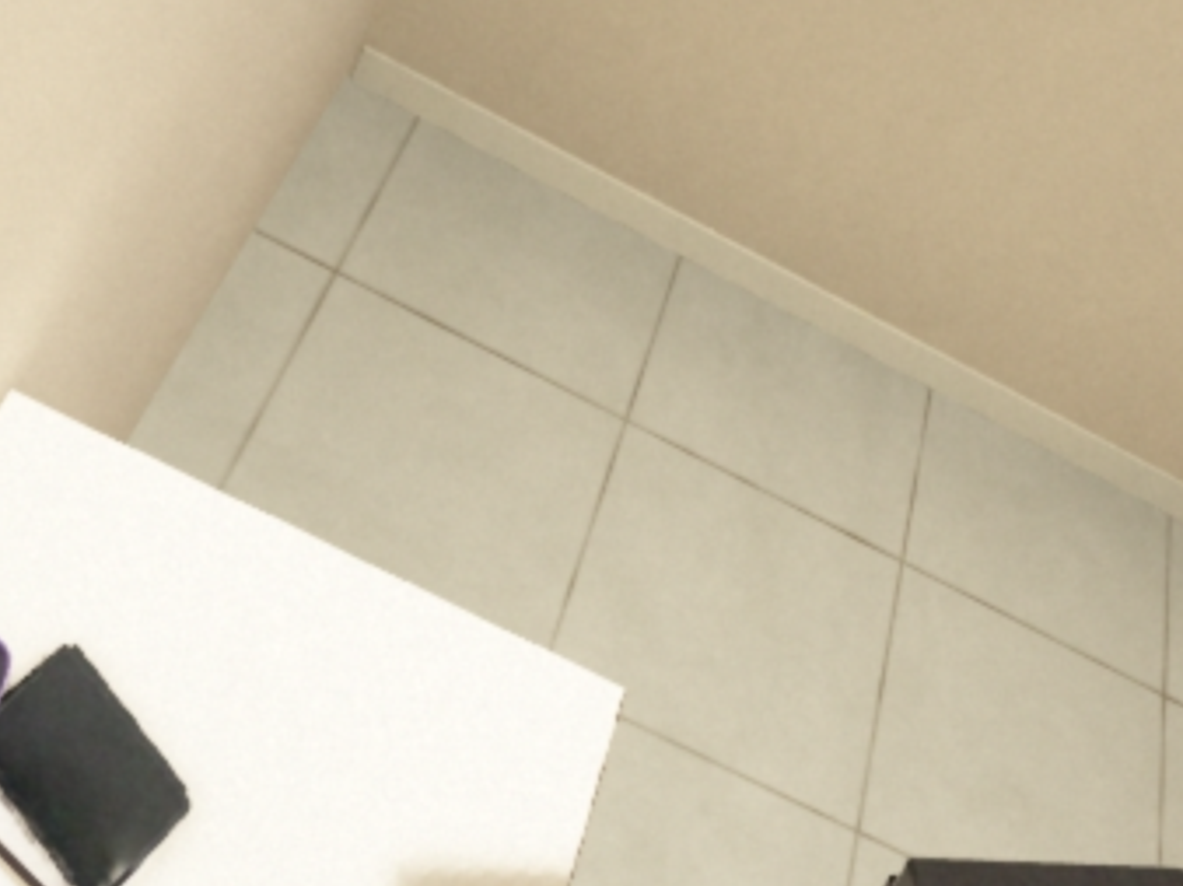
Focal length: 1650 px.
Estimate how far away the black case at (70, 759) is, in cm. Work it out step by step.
Real size: about 13.0 cm
Edge pixels: (14, 686), (146, 859)
Size in pixels = sqrt((146 - 14)^2 + (859 - 686)^2) = 218 px
Distance = focal length * real size / size in pixels = 1650 * 13.0 / 218 = 98.4 cm
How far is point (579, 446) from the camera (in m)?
2.270
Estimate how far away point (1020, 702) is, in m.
2.333
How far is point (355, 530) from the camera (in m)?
2.051
